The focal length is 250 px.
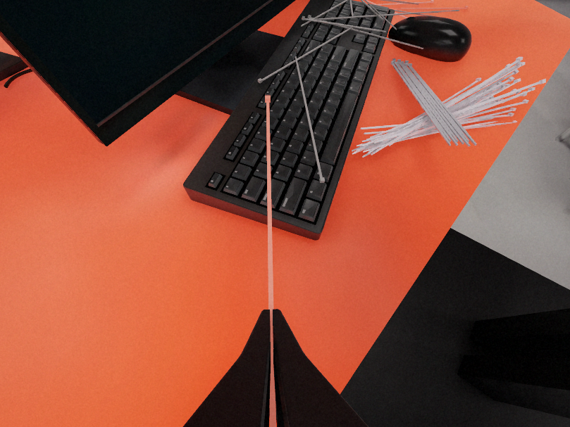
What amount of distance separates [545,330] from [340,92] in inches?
22.29

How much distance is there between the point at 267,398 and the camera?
0.083 meters

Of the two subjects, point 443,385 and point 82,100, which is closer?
point 82,100

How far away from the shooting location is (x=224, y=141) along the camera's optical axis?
0.832ft

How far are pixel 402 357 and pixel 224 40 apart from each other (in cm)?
73.2

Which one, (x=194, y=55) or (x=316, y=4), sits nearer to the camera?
(x=194, y=55)

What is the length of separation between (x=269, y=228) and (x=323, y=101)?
0.228 m

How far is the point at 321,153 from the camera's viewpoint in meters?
0.258

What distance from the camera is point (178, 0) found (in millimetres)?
187

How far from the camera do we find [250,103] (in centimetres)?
28.4

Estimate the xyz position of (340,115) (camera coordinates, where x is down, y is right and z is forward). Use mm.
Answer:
(-110, 59, 281)

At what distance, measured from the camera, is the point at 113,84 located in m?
0.169

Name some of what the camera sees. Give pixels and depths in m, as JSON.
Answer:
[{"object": "cable tie", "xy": [273, 418], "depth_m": 0.084}]

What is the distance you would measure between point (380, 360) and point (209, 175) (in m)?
0.625

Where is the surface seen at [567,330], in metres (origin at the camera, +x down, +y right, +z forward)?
(0.194, 0.462, 0.452)

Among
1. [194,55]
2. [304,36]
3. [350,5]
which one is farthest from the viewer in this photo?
[350,5]

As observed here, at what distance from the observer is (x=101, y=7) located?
14.8 centimetres

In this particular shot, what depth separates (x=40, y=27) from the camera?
0.421ft
